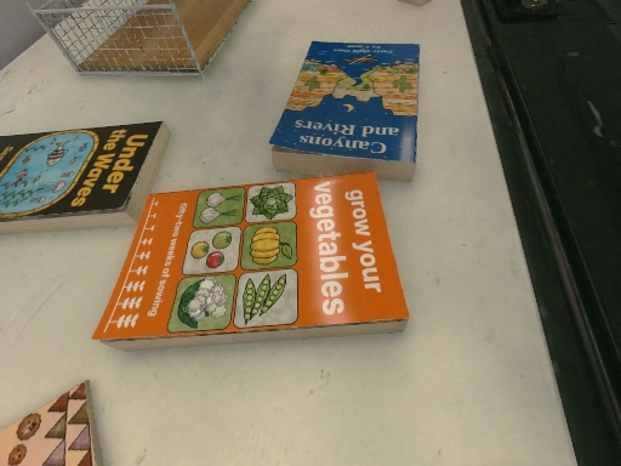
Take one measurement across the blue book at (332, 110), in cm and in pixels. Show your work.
Physical size ≈ 13.0 cm
Endpoints: (285, 109), (418, 113)
Size in pixels = √((418 − 285)² + (113 − 109)²) = 133 px
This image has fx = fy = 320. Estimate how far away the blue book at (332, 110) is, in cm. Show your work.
Depth = focal length × physical size / size in pixels = 320 × 13.0 / 133 = 31.3 cm
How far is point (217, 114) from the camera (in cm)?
37.5
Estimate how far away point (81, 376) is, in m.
0.220
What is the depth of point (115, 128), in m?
0.349
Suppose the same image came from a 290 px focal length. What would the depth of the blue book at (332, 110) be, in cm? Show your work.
Depth = focal length × physical size / size in pixels = 290 × 13.0 / 133 = 28.3 cm
